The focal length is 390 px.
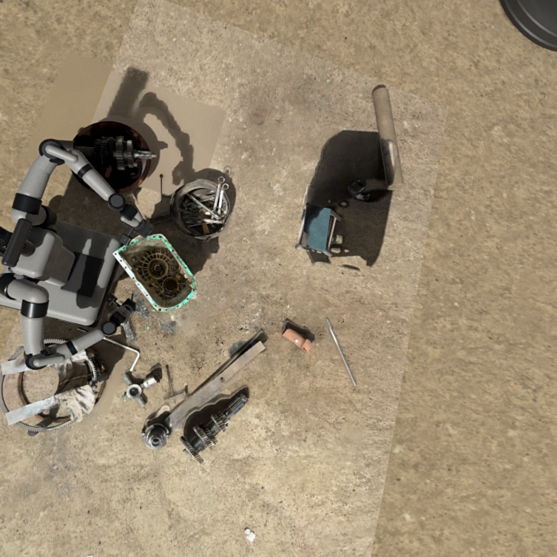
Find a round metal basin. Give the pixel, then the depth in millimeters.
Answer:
(203, 191), 2314 millimeters

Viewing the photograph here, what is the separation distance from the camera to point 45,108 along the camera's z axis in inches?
87.65

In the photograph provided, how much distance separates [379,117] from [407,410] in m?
1.886

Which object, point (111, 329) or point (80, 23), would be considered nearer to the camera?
point (111, 329)

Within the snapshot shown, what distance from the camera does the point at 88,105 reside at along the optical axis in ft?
7.473

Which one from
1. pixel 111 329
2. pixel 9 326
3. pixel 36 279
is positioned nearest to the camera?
pixel 36 279

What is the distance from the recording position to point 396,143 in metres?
2.552

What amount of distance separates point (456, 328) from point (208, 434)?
5.498 feet

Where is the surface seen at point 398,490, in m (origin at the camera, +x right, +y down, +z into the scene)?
(0.706, 1.249, 2.297)

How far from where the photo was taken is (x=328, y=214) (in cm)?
223.1

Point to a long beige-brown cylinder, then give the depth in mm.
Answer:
(393, 169), 2511 mm

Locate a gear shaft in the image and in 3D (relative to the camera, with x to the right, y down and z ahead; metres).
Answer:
(220, 419), at (-0.308, 0.744, 2.062)

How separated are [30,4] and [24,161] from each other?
0.993 metres

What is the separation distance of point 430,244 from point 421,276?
232 millimetres

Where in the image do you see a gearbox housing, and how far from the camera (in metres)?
(139,266), 2.126 metres

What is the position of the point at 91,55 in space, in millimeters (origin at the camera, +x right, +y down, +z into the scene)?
(-1122, -1341, 2329)

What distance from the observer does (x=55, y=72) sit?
2.270 m

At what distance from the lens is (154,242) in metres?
1.971

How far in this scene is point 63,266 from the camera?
180.2 cm

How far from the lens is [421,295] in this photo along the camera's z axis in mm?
2524

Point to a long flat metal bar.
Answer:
[203, 395]

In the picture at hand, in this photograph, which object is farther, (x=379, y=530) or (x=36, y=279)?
(x=379, y=530)
